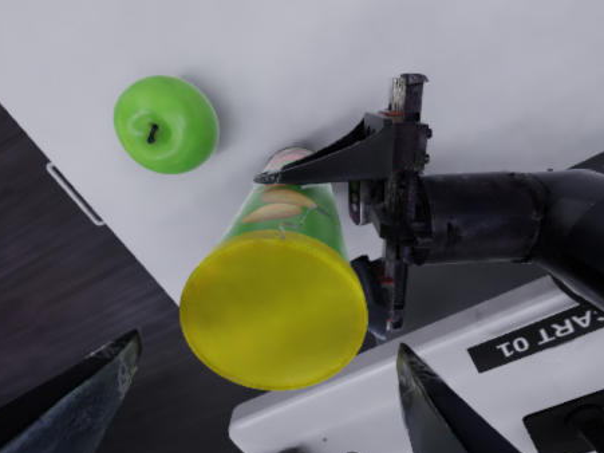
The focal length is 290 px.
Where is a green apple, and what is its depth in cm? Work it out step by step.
Pixel: (164, 115)
Endpoints: (132, 158), (200, 91)
Size in pixels = √((200 − 132)² + (158 − 91)²) = 95 px
True size ≈ 7.5 cm
Depth = focal length × true size ÷ size in pixels = 290 × 7.5 ÷ 95 = 22.9 cm
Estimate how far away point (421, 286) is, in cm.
54.6
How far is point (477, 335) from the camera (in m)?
0.272
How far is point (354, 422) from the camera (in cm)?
30.4
